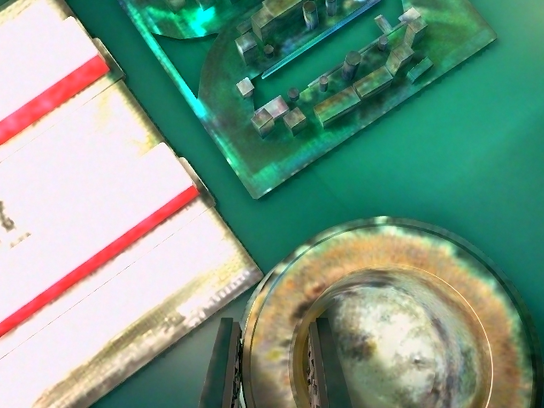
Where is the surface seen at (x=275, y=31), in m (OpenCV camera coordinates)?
(0.002, -0.092, 0.291)

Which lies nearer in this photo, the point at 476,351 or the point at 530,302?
the point at 476,351

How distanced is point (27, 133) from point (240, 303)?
0.145 meters

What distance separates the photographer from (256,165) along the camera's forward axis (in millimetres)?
278

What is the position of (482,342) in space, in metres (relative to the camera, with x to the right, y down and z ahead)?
(0.068, 0.045, 0.176)

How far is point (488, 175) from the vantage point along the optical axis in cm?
27.4

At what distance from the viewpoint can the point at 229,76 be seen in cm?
28.8

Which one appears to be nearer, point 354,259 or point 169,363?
point 354,259

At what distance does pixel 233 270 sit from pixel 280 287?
9.3 cm

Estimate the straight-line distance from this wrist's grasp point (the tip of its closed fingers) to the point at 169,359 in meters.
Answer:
0.099

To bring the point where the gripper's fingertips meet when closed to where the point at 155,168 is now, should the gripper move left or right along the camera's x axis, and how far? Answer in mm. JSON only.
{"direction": "left", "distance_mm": 58}

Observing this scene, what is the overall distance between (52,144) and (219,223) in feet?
0.327

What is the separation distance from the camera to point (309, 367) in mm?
178

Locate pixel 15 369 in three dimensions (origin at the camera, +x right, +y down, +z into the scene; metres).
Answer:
(-0.125, 0.081, 0.265)

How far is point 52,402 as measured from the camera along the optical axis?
0.261 meters

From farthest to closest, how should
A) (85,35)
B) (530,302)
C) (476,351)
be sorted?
(85,35) → (530,302) → (476,351)

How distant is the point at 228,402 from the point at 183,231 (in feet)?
0.460

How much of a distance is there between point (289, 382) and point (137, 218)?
0.125 meters

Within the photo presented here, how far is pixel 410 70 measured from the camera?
0.905ft

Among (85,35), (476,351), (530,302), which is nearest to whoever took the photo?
(476,351)

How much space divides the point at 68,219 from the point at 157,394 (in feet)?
0.313

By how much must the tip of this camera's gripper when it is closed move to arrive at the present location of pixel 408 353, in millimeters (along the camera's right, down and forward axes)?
(49, 6, 15)

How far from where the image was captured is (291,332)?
176 mm

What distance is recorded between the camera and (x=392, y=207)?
274mm

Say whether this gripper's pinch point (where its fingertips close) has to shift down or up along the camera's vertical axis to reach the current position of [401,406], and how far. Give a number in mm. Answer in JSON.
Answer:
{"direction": "down", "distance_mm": 24}

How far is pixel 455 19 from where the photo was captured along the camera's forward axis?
0.287 meters

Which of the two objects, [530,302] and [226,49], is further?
[226,49]
